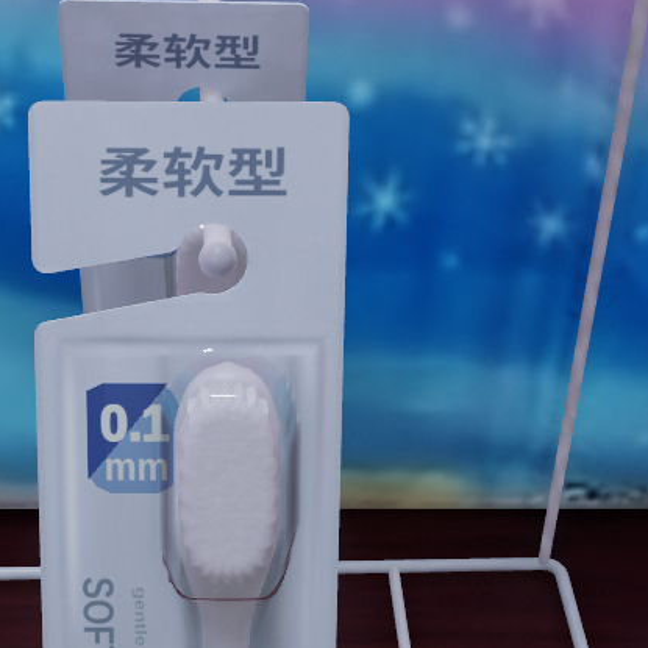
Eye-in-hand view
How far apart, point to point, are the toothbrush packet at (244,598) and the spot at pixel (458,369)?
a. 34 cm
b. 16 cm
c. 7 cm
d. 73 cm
a
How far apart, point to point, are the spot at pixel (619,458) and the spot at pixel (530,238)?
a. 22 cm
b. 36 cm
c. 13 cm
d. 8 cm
c
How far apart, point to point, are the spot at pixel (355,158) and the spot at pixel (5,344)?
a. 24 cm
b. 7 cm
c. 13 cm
c
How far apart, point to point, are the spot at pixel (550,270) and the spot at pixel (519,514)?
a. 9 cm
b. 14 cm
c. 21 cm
b
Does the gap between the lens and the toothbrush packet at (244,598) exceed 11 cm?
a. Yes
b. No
a
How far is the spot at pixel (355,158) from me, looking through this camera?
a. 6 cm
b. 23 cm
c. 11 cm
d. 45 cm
d
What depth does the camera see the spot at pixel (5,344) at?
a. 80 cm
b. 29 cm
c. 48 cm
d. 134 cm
c
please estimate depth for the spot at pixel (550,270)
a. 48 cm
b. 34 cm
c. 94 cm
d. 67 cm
a
